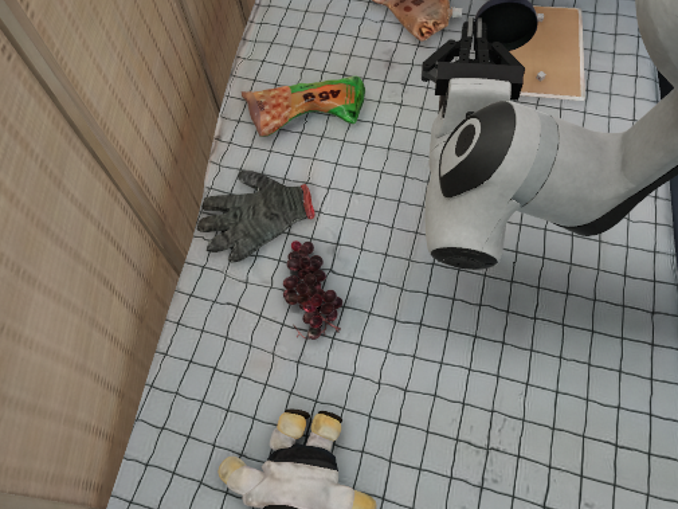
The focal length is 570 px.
* **the grey knitted glove at (251, 215) distance from lens:** 872 millimeters
* **depth reading for the point at (479, 156):** 513 millimeters
* **depth at the point at (357, 453):** 719 millimeters
* **distance to the point at (173, 476) minus distance to the point at (24, 120):** 101 millimeters
